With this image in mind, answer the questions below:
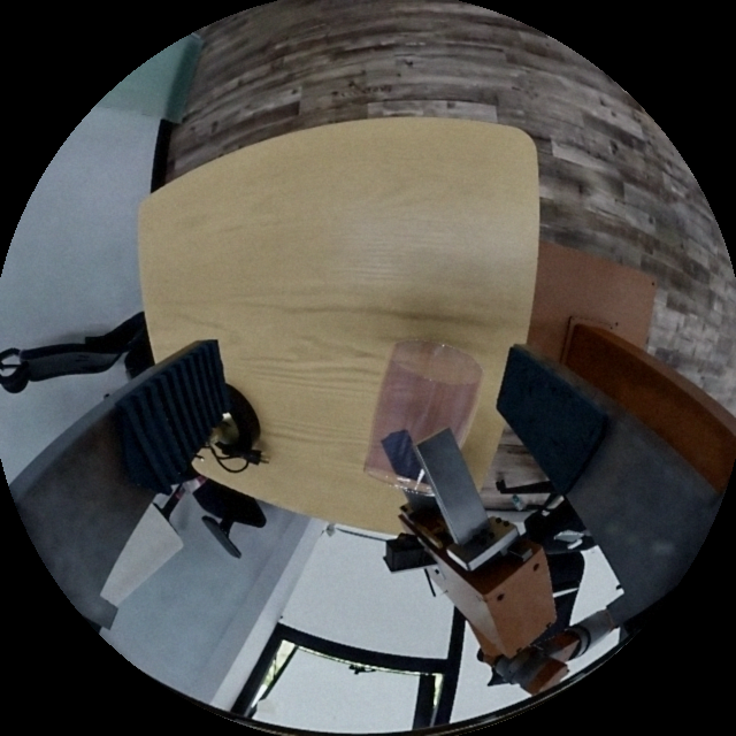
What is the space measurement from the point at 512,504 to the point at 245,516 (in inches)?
57.77

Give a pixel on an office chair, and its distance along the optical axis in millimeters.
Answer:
[112,344], 662 millimeters

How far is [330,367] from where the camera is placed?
0.988ft

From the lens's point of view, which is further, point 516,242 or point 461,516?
point 516,242

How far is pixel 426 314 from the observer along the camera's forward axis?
25.1cm

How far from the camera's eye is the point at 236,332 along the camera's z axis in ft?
1.041

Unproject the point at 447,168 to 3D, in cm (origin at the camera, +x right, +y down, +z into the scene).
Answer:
(7.6, -18.9, 18.9)

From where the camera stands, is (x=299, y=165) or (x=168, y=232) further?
(x=168, y=232)

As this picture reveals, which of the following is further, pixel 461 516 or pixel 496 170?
pixel 496 170

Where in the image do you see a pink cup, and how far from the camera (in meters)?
(427,386), 0.153 meters

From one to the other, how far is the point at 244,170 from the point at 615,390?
752 mm

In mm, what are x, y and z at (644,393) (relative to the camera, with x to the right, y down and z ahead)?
(508, 48, 283)

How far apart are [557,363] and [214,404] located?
9.8cm

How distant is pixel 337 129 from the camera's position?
7.55 inches

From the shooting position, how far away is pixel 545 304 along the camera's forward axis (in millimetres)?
595

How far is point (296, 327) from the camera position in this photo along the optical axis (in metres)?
0.292

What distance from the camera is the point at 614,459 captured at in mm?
31

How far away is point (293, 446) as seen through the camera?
37.0 centimetres

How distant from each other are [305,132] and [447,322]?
26.5 centimetres
